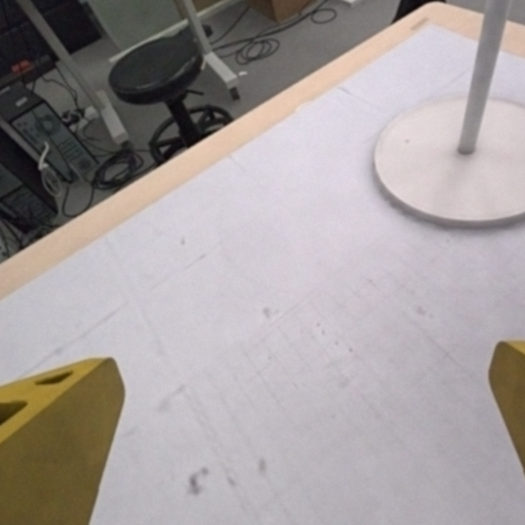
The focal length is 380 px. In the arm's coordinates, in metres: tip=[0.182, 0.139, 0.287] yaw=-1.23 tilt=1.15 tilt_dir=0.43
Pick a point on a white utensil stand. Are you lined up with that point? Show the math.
White utensil stand: pixel (498, 169)
Spot straight below the gripper: (369, 470)
Error right in the picture: about 0.179 m
Error up in the picture: about 0.271 m
Picture right, in the arm's axes = (cos(yaw), sin(yaw)) = (cos(-1.23), sin(-1.23)) = (0.334, -0.942)
Picture up, in the arm's axes = (-sin(yaw), cos(yaw)) = (0.942, 0.334)
Move = error right * picture right + error up * picture up = 0.179 * (0.334, -0.942) + 0.271 * (0.942, 0.334) = (0.315, -0.078) m
Goal = tip + move = (0.182, 0.139) + (0.315, -0.078) = (0.497, 0.061) m
Distance to move = sqrt(0.315^2 + (-0.078)^2) = 0.325 m
Lined up (within 0.02 m)? 0.325 >= 0.02, so no
